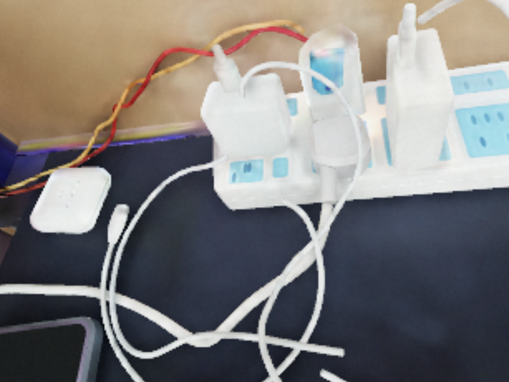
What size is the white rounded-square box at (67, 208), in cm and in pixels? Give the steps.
Real span ~ 4.7 cm
Endpoints: (56, 232), (88, 168)
Apparent span = sqrt((88 - 56)**2 + (232 - 168)**2) = 72 px
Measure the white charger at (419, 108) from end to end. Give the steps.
Real span ~ 6.6 cm
Endpoints: (419, 31), (419, 167)
Apparent span = 167 - 31 = 136 px
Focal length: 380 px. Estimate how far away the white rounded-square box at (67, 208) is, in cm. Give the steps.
Depth = focal length * real span / apparent span = 380 * 4.7 / 72 = 24.8 cm
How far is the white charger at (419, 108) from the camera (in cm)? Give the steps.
Depth = focal length * real span / apparent span = 380 * 6.6 / 136 = 18.4 cm
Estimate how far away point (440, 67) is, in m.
0.17
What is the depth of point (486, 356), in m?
0.18
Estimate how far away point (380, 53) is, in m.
0.24
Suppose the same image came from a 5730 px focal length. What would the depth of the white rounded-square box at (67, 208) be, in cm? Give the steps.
Depth = focal length * real span / apparent span = 5730 * 4.7 / 72 = 374.0 cm
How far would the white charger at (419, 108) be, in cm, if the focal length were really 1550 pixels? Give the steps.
Depth = focal length * real span / apparent span = 1550 * 6.6 / 136 = 75.2 cm
